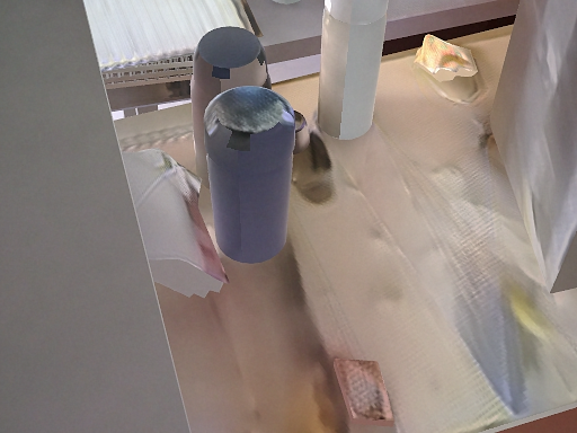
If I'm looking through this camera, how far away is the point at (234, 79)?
Approximately 0.863 m.
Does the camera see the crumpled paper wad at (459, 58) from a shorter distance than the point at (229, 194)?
No.
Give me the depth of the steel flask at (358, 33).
Approximately 0.921 m.
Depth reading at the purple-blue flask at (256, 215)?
Approximately 0.868 m.
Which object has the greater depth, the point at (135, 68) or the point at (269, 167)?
The point at (135, 68).
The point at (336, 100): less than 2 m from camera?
Yes.
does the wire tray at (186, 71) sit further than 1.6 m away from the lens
No.
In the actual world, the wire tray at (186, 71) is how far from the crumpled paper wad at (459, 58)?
Approximately 0.339 m.
